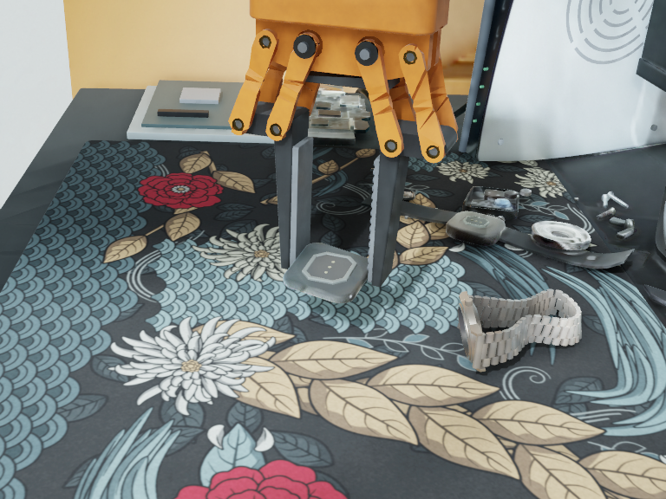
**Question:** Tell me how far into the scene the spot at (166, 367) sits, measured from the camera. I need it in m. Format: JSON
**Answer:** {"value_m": 0.400}

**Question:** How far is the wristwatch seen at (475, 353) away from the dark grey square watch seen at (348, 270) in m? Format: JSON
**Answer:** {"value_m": 0.072}

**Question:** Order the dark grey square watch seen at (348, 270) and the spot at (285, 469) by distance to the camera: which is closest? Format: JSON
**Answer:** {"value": "spot at (285, 469)"}

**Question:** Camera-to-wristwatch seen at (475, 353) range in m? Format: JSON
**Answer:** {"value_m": 0.395}

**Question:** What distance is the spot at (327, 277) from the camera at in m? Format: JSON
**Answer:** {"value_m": 0.411}

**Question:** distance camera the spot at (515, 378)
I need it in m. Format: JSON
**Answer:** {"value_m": 0.406}

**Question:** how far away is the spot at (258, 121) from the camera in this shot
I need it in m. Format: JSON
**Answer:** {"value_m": 0.405}

